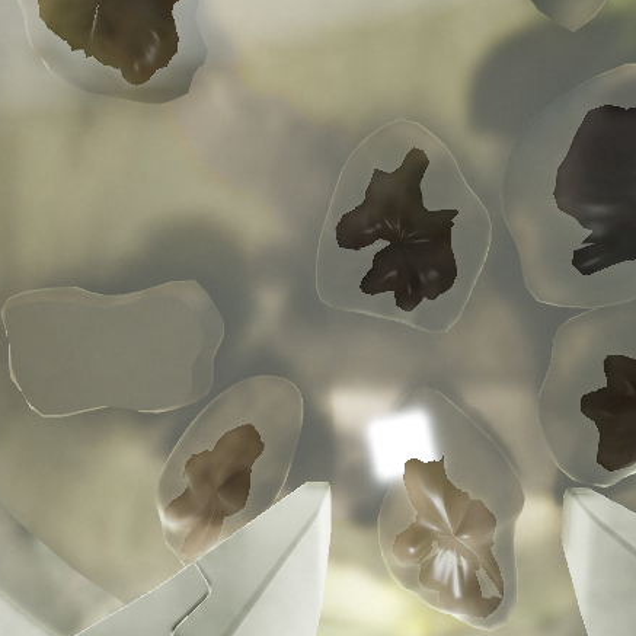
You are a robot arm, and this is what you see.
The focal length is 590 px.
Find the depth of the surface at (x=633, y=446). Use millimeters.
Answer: I'd estimate 92 millimeters.
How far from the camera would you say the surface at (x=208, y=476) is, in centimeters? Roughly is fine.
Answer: That's 10 centimeters.
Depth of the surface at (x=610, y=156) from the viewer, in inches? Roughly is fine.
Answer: 3 inches from the camera.
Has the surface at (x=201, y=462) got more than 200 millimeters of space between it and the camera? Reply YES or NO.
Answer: NO
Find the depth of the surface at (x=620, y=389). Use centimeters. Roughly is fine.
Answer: It's 9 centimeters away.
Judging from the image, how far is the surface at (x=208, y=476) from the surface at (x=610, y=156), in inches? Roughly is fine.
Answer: About 3 inches apart.
